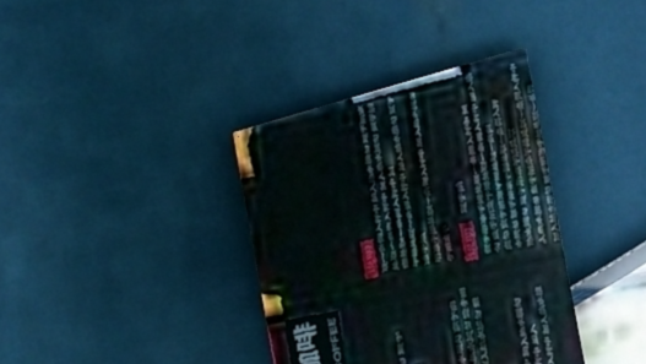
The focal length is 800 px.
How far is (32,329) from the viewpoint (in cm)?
34.7

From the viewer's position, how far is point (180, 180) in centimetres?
33.1

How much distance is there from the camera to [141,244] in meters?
0.34

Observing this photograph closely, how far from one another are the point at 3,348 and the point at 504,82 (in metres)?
0.23

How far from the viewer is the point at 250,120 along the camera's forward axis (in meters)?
0.33

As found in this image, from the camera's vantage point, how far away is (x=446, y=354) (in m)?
0.30

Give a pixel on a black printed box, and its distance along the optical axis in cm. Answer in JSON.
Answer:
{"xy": [369, 286], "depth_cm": 30.3}

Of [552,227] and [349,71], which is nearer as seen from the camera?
[552,227]

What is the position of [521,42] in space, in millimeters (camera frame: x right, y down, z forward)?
(79, -55, 309)

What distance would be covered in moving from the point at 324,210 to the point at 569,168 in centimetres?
10.0

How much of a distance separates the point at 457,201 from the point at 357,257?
1.73 inches

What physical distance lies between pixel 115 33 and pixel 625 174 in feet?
0.70

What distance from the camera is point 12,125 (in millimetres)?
335

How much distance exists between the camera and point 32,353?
1.144 ft

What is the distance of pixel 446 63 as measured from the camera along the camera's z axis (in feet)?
1.03

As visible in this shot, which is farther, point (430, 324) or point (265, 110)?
point (265, 110)

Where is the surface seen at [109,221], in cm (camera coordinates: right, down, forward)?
(-8.7, 1.6, 33.7)
